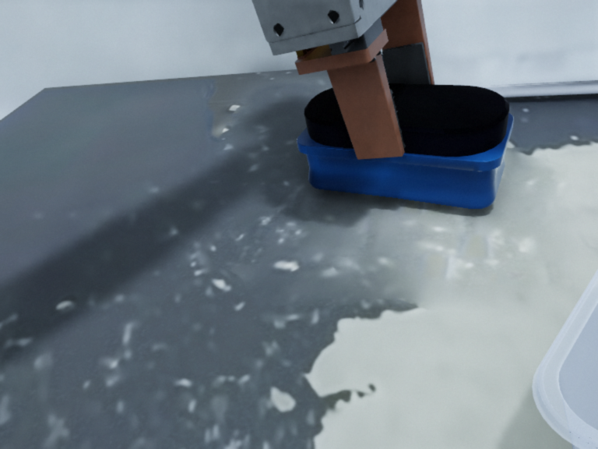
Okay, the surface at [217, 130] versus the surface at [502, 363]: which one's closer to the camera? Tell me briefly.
Looks like the surface at [502, 363].
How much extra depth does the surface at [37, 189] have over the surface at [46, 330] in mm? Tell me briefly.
The surface at [37, 189] is 127 millimeters farther back.
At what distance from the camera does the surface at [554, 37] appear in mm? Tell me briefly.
Close to 358 millimeters.
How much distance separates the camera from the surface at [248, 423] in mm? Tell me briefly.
The surface at [248, 423] sits about 207 millimeters away.
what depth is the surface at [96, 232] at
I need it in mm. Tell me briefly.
Depth: 335 millimeters.
